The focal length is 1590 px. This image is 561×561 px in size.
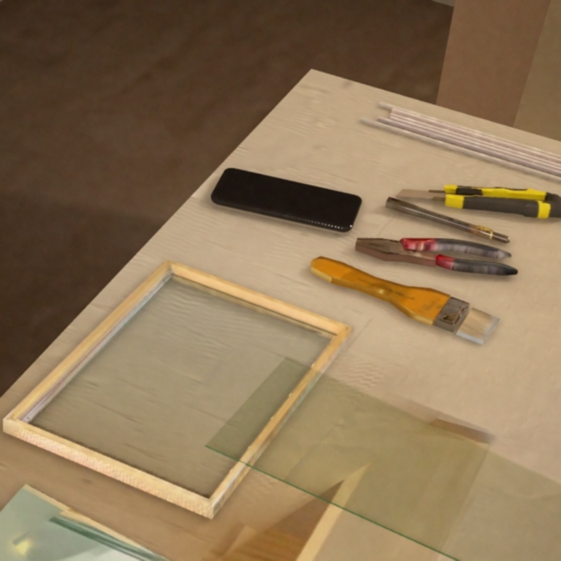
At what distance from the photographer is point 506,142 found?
6.688 feet

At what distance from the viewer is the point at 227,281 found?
5.571ft

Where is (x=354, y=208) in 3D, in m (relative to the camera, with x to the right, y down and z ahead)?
(0.086, -0.084, 1.855)

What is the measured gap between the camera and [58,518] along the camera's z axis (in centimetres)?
138.8

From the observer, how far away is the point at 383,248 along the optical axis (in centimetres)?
179.1

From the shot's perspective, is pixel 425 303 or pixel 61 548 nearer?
pixel 61 548

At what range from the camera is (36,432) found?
1464mm

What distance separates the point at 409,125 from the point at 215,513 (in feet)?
2.555

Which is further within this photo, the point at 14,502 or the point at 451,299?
the point at 451,299

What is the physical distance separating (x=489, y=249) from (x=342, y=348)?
0.849ft

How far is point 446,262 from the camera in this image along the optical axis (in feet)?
5.844

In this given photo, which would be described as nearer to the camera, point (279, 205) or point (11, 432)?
point (11, 432)

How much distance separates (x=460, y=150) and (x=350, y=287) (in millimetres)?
356

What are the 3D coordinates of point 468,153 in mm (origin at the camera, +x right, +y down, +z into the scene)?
(237, -161, 2007)

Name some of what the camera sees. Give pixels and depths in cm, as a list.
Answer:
- black phone (269, 202): 184.6 cm
- orange handled paint brush (435, 307): 171.3 cm

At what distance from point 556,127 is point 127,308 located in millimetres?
1296

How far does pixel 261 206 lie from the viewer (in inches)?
72.36

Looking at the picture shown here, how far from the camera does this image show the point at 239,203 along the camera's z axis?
6.030 feet
